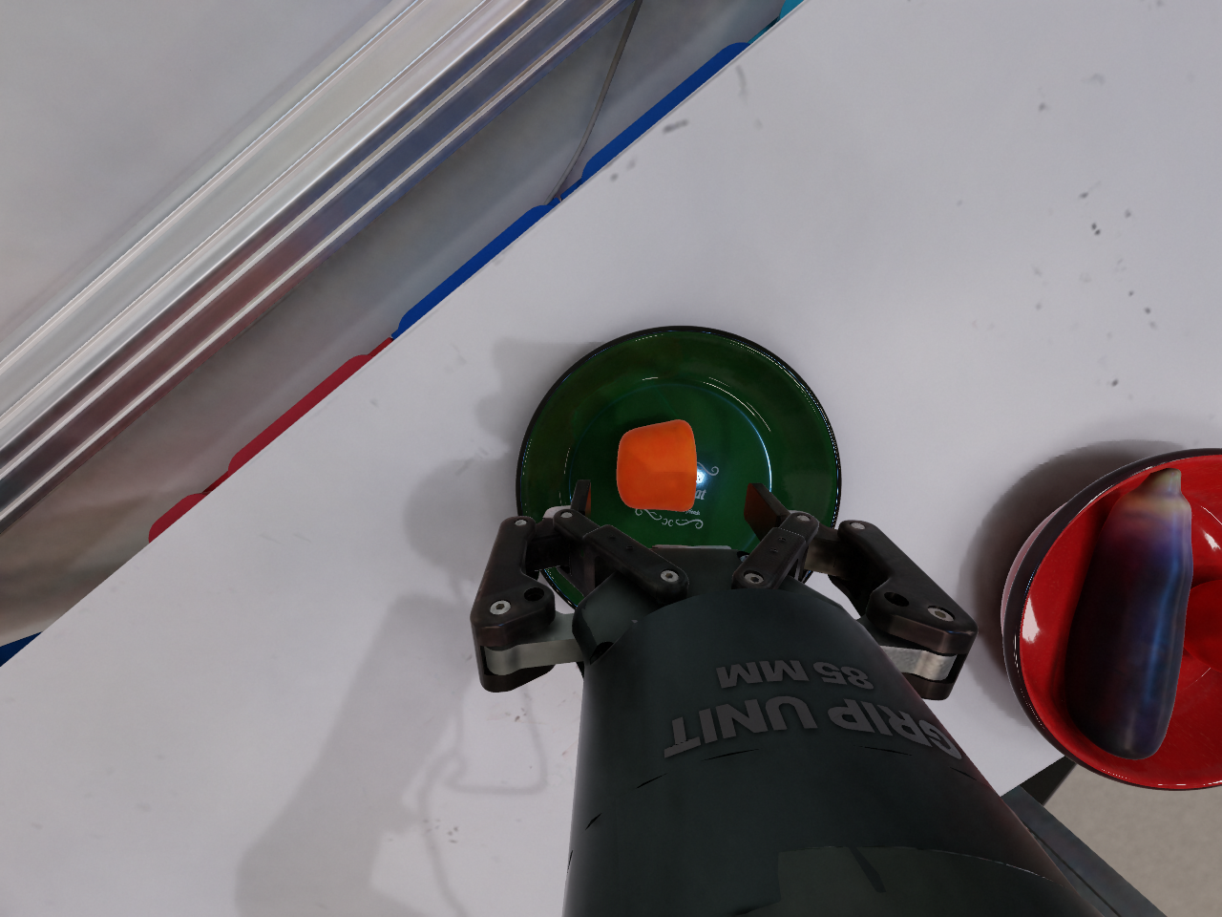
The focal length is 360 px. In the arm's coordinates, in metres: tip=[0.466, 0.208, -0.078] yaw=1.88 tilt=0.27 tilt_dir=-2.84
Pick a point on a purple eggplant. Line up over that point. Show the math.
Purple eggplant: at (1153, 537)
Where the gripper would land: (663, 485)
Error right in the image ≈ 0.336 m
Error up in the image ≈ -0.036 m
Image right, in the arm's axes = (cos(yaw), sin(yaw)) = (cos(1.88), sin(1.88)) = (-0.304, 0.953)
Image up, in the arm's axes = (-sin(yaw), cos(yaw)) = (-0.953, -0.304)
Move = error right × image right + error up × image up = 0.336 × (-0.304, 0.953) + (-0.036) × (-0.953, -0.304) = (-0.068, 0.331) m
New position = tip + move = (0.466, 0.208) + (-0.068, 0.331) = (0.398, 0.539) m
Length of the move = √((-0.068)² + 0.331²) = 0.338 m
Already lined up (within 0.02 m)? 0.338 ≥ 0.02, so no
